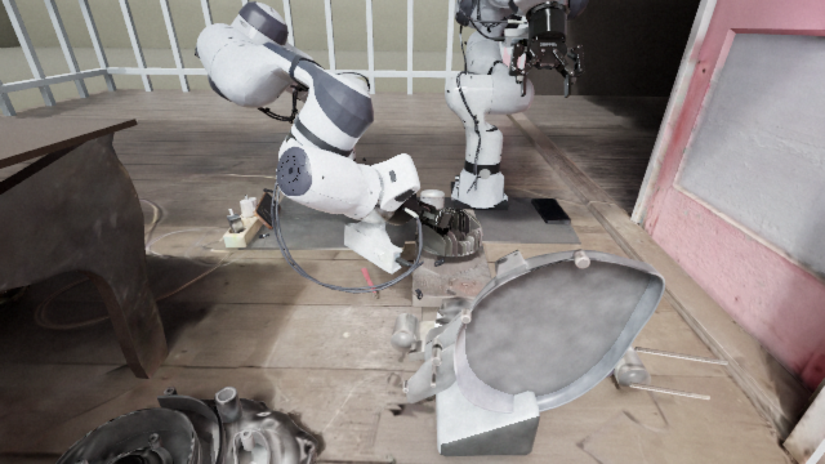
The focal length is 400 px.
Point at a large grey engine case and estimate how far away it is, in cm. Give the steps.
Position in the image: (594, 311)
Opposite edges: (403, 389), (654, 311)
Size in pixels = √((654 − 403)² + (389 − 311)²) = 263 px
Actual size ≈ 34.4 cm
Distance = focal length × actual size ÷ size in pixels = 400 × 34.4 ÷ 263 = 52.3 cm
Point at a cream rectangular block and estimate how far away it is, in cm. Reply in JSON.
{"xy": [253, 227], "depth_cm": 110.3}
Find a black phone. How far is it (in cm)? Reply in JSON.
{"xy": [558, 215], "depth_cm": 121.2}
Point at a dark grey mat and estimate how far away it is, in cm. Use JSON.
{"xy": [500, 228], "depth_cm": 116.7}
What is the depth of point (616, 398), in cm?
65.7
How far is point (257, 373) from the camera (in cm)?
69.8
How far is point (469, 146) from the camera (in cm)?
121.1
